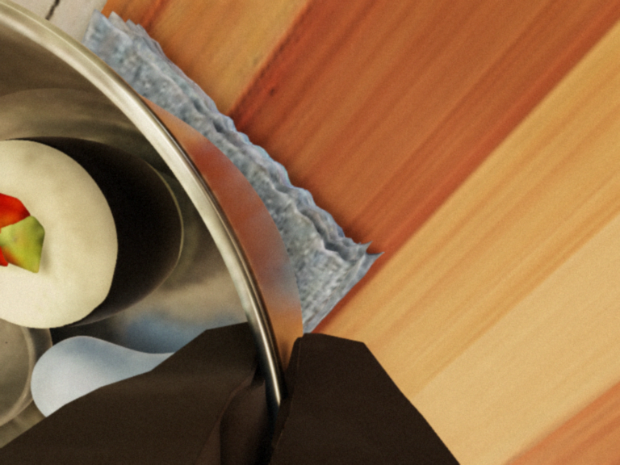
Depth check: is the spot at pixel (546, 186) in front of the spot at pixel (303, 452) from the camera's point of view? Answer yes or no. No.
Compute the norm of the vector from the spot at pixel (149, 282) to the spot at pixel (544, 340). As the crow flies, the spot at pixel (149, 282) to the spot at pixel (544, 340) is 0.094 m.
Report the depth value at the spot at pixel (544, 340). The range from the camera to the spot at pixel (544, 340) is 0.108 m.
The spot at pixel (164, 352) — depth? In camera coordinates, the spot at pixel (164, 352) has a depth of 0.105 m.
